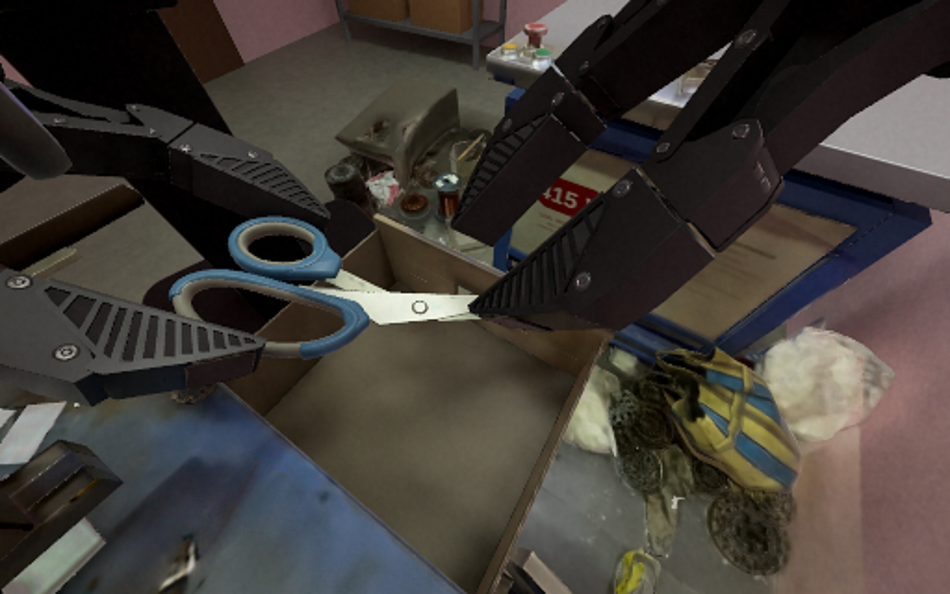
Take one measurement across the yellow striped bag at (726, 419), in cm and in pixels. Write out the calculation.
True span ≈ 20.6 cm
Edge pixels: (688, 445), (769, 391)
Span in pixels = sqrt((769 - 688)^2 + (445 - 391)^2) = 97 px
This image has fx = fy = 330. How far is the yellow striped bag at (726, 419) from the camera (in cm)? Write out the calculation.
Distance = focal length * true span / span in pixels = 330 * 20.6 / 97 = 70.1 cm
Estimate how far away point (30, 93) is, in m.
0.136
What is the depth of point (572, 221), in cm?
10.2
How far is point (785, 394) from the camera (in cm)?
78.3
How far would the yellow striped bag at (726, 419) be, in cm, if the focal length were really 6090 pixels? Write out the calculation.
Distance = focal length * true span / span in pixels = 6090 * 20.6 / 97 = 1293.3 cm
